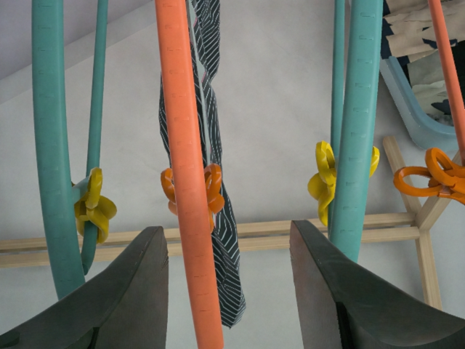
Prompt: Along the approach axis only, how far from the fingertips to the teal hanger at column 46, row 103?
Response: 1.8 inches

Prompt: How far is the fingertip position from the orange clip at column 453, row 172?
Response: 4.2 inches

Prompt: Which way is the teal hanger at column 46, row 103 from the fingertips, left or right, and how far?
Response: 2.2 inches to the left

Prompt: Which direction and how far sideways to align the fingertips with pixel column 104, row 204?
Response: 1.9 inches to the left

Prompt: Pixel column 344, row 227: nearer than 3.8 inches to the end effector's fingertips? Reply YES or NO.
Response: YES

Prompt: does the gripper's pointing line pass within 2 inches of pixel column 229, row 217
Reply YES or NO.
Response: NO

